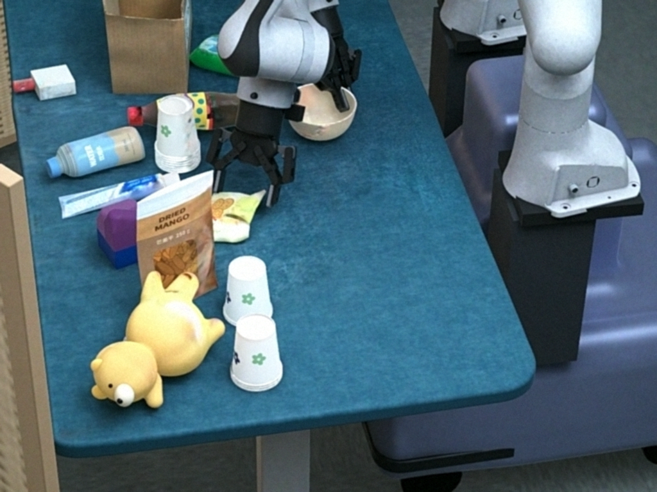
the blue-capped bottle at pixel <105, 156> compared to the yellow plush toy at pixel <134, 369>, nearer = yellow plush toy
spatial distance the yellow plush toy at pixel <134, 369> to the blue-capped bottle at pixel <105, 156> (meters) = 0.57
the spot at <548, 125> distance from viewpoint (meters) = 2.96
